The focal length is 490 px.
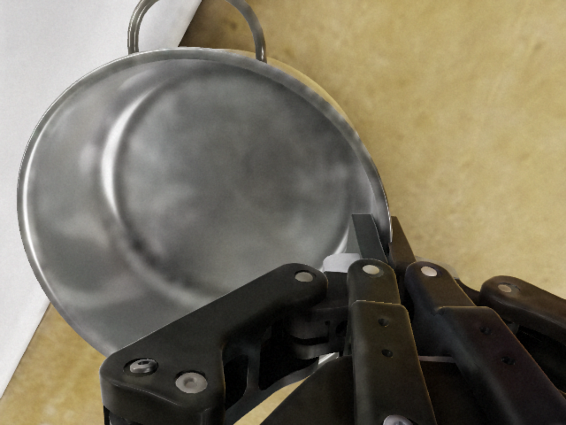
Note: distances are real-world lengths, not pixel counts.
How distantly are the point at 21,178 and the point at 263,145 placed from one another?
86mm

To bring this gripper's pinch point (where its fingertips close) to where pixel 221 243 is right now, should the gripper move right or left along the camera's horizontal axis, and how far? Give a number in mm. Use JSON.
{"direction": "left", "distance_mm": 58}

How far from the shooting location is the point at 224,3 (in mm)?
196

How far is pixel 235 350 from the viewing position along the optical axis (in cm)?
10.1

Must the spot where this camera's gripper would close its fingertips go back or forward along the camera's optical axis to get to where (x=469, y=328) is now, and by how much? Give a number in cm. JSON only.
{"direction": "back", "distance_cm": 7.5}

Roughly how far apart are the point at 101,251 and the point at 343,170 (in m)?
0.10

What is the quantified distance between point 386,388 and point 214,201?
137 millimetres

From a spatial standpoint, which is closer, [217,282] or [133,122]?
[133,122]

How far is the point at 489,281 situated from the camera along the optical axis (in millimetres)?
122

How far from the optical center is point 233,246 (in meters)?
0.21

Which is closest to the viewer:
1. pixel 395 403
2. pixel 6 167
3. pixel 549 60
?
pixel 395 403

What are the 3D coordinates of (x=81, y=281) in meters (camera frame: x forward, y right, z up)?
(0.184, -0.076, -0.026)

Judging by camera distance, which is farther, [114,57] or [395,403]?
[114,57]

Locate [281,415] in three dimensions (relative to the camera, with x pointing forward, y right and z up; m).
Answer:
(0.081, 0.000, -0.034)

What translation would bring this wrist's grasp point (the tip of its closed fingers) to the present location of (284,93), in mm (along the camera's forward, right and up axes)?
(12, -31, 55)

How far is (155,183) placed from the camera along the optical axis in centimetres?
20.5

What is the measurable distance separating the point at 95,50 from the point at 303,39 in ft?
0.29

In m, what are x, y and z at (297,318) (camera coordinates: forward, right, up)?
(0.120, 0.004, -0.026)

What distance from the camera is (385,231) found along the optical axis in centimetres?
14.5

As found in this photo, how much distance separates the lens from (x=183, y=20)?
0.630ft

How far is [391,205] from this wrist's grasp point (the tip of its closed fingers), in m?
0.05

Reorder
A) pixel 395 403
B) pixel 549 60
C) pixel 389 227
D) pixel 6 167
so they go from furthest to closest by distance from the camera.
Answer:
pixel 6 167 > pixel 549 60 > pixel 389 227 > pixel 395 403

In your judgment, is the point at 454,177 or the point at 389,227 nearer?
the point at 389,227

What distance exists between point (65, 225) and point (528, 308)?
155mm

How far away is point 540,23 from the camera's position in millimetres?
187

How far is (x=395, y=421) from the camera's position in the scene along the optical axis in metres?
0.07

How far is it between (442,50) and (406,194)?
0.06 meters
